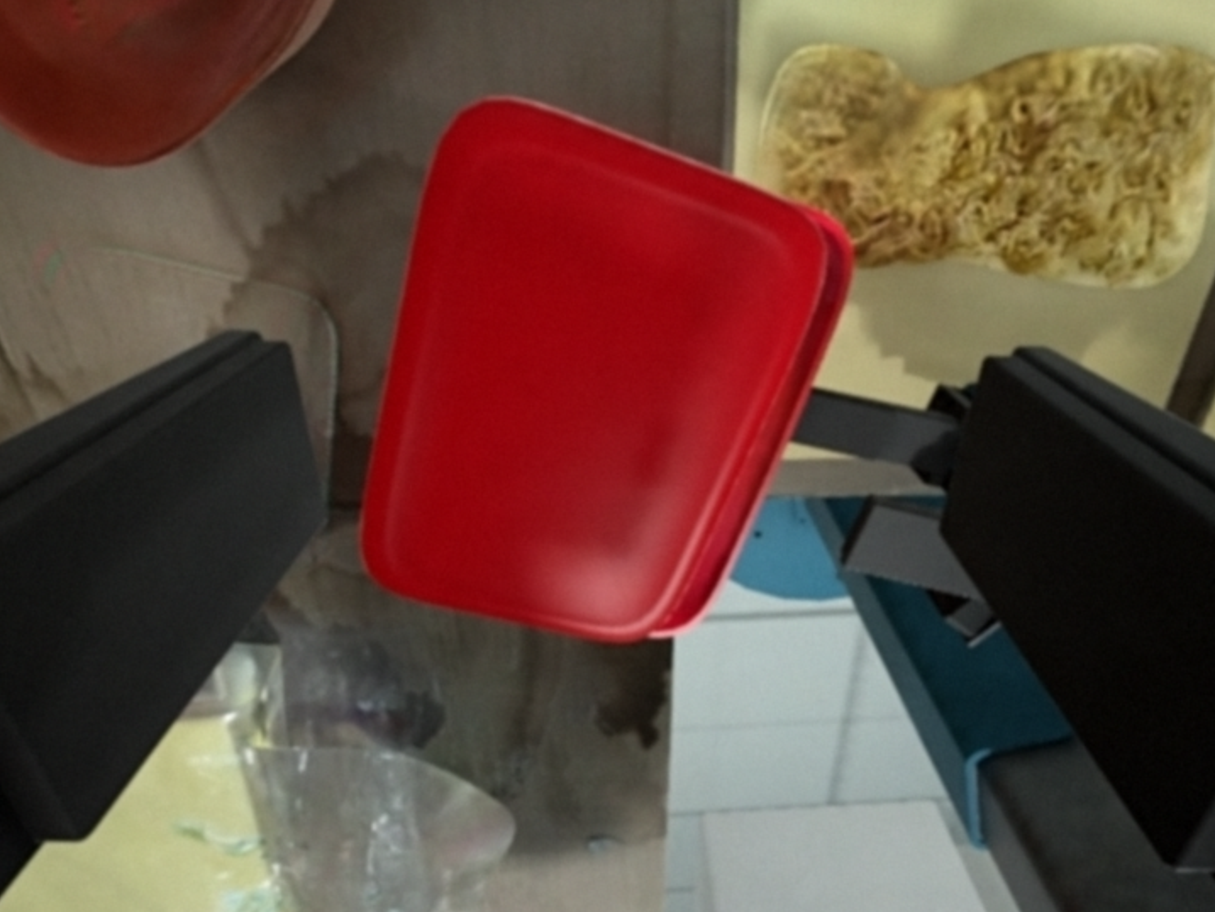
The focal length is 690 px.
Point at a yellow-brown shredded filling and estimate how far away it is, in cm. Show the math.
Location: (900, 165)
Edge pixels: (757, 138), (1209, 171)
Apparent size = sqrt((1209 - 757)^2 + (171 - 138)^2) = 453 px
Real size ≈ 19.7 cm
Depth = focal length * real size / apparent size = 690 * 19.7 / 453 = 30.0 cm
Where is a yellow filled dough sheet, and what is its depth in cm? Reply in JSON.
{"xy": [922, 19], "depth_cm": 27.0}
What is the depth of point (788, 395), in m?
0.223
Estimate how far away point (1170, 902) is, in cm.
44.4
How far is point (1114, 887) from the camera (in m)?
0.459
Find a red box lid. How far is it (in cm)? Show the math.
Location: (646, 297)
Edge pixels: (396, 325), (753, 444)
Apparent size = sqrt((753 - 396)^2 + (444 - 325)^2) = 376 px
Real size ≈ 11.3 cm
Depth = focal length * real size / apparent size = 690 * 11.3 / 376 = 20.7 cm
